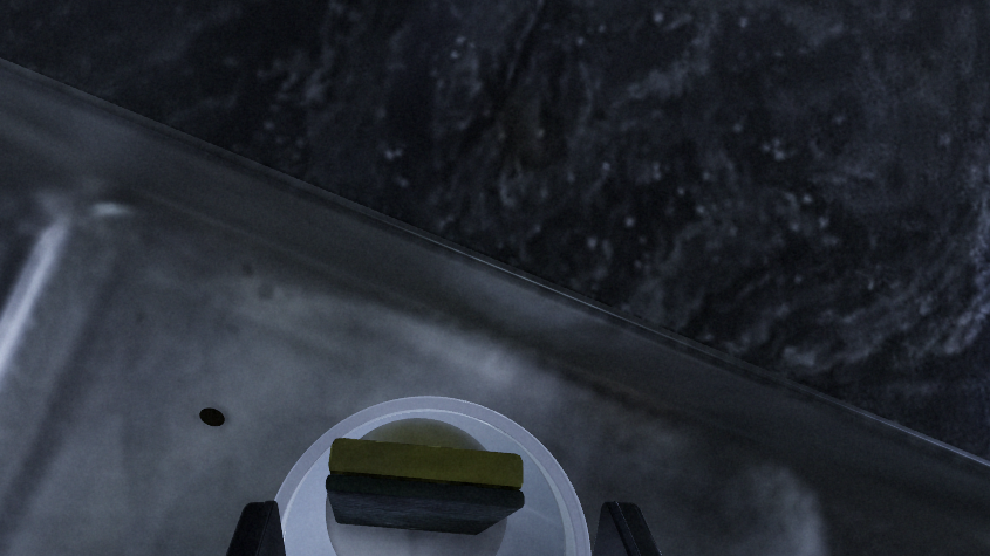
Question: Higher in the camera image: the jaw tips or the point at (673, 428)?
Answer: The point at (673, 428).

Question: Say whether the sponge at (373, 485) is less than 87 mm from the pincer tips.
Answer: Yes.

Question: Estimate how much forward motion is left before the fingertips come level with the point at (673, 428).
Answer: 111 mm.

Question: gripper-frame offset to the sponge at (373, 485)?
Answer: Left by 20 mm, then down by 29 mm, then forward by 40 mm.

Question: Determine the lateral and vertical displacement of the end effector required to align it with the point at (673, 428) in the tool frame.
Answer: Right by 116 mm, then down by 56 mm.

